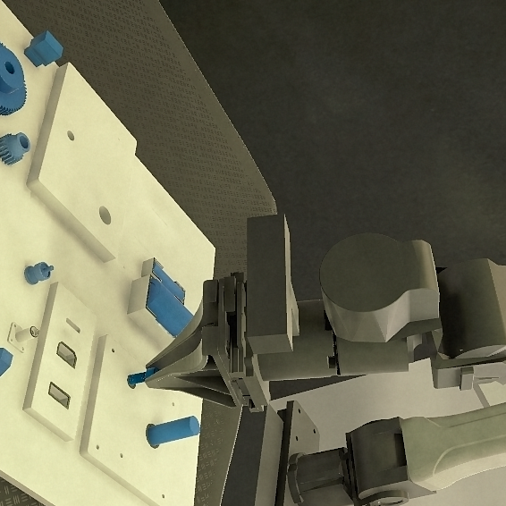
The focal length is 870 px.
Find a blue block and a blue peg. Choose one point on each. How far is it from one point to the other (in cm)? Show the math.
Blue block: at (37, 55), depth ≈ 73.3 cm
Blue peg: at (155, 433), depth ≈ 71.8 cm
Difference in the image plane ≈ 33.2 cm
Depth difference = 73.3 - 71.8 = 1.5 cm
Total distance = √(difference in the image plane² + depth difference²) = √(33.2² + 1.5²) = 33.2 cm
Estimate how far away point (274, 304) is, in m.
0.55
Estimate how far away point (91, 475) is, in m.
0.66
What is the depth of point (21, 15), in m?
0.76
